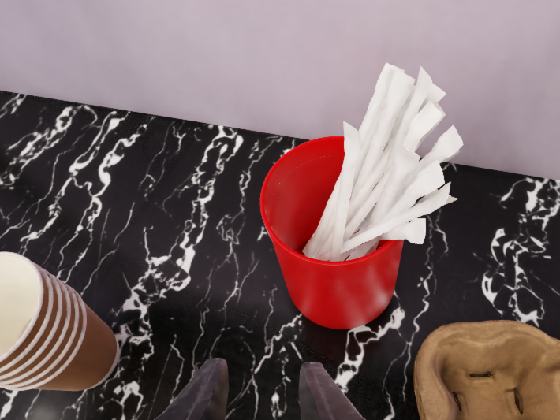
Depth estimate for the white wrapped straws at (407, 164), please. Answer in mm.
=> About 249 millimeters
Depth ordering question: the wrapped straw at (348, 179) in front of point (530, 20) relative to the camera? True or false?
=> True
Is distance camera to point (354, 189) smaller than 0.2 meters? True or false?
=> False
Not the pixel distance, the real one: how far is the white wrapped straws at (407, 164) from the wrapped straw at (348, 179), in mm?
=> About 43 millimeters
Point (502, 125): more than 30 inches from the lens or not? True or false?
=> False
